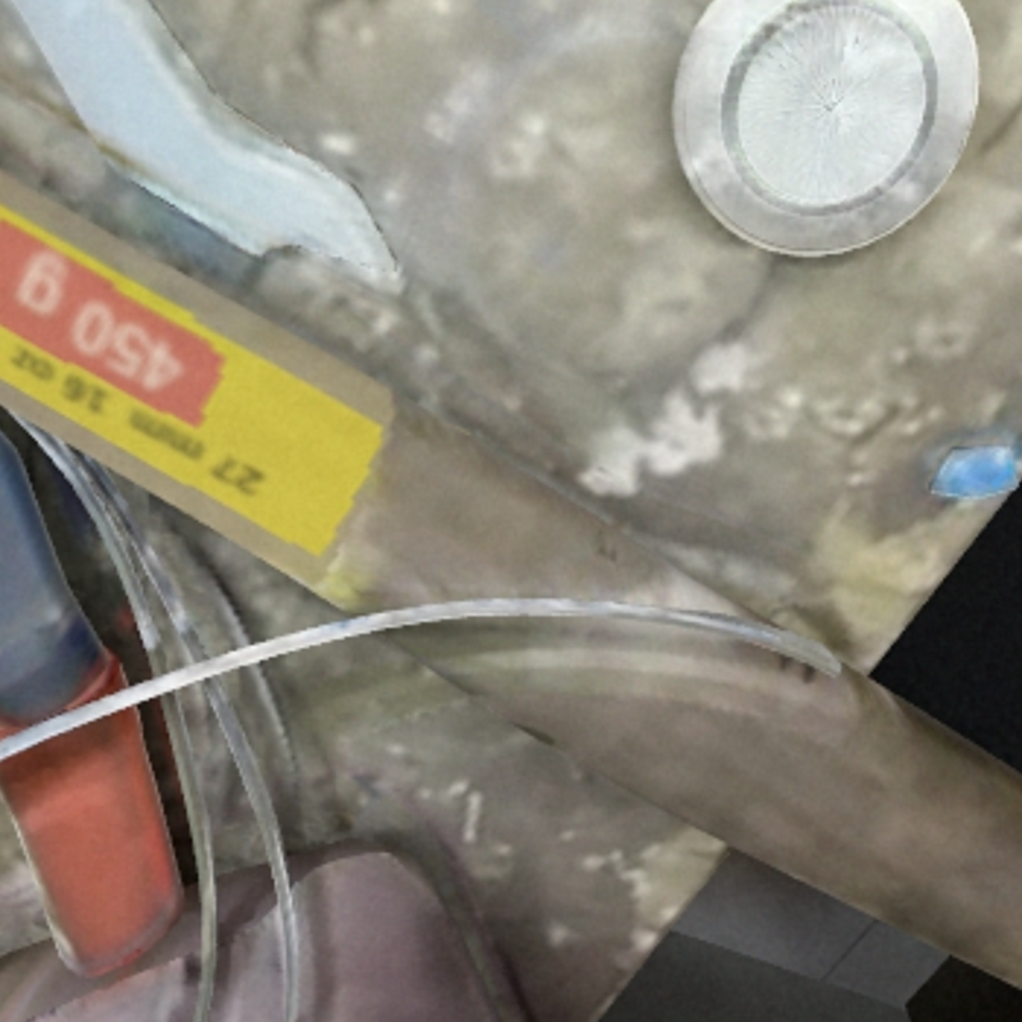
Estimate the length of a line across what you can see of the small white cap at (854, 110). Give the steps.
Real span ≈ 3.9 cm
Edges: (692, 29), (957, 161)
Apparent span = √((957 − 692)² + (161 − 29)²) = 296 px
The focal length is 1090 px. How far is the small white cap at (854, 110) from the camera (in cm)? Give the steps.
Depth = focal length × real span ÷ apparent span = 1090 × 3.9 ÷ 296 = 14.4 cm
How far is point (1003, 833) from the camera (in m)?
0.170
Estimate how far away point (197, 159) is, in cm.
14.5
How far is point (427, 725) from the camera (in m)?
0.188
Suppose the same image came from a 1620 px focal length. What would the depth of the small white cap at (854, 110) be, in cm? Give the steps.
Depth = focal length × real span ÷ apparent span = 1620 × 3.9 ÷ 296 = 21.3 cm
